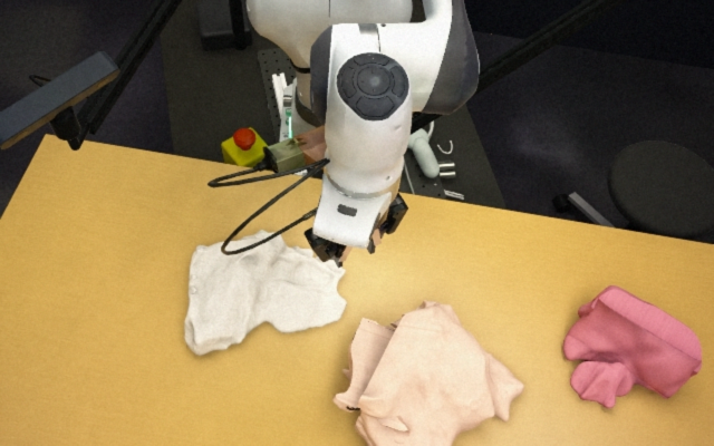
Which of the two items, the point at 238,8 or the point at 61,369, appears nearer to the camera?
the point at 61,369

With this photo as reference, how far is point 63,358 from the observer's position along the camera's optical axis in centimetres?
101.9

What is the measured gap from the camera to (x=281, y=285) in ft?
3.544

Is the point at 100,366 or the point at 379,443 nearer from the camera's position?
the point at 379,443

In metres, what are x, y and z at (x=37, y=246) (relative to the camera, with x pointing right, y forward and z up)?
(-0.536, 1.117, -0.040)

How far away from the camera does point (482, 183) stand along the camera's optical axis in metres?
1.346

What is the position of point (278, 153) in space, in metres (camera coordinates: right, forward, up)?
(-0.094, 0.794, 0.083)

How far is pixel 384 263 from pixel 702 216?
1196 millimetres

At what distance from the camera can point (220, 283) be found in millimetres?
1053

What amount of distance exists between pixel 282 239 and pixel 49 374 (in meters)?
0.408

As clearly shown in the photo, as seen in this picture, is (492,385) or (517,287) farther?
(517,287)

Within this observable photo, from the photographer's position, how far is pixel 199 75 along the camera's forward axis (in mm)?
1450

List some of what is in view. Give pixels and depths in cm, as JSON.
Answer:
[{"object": "white grey towel", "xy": [277, 292], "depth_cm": 107.4}, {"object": "pink cloth", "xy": [608, 336], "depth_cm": 102.5}, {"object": "peach cloth", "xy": [432, 396], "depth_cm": 93.3}]

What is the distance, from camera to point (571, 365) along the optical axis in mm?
1059

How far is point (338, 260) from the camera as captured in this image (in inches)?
35.66

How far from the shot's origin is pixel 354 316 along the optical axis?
1.083 m

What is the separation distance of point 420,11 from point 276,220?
713mm

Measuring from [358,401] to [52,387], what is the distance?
0.465 metres
